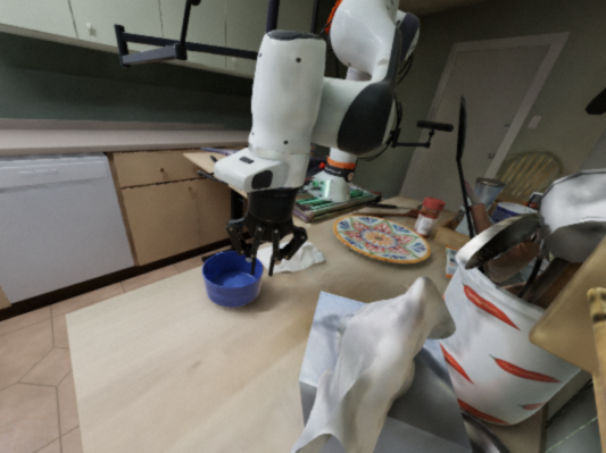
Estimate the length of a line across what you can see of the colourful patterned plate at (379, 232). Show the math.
Physical size ≈ 26.3 cm
Edges: (333, 227), (430, 251)
Size in the image = √((430 − 333)² + (251 − 227)²) = 100 px
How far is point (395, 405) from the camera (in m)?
0.166
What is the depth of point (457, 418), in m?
0.162
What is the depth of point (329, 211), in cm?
94.8
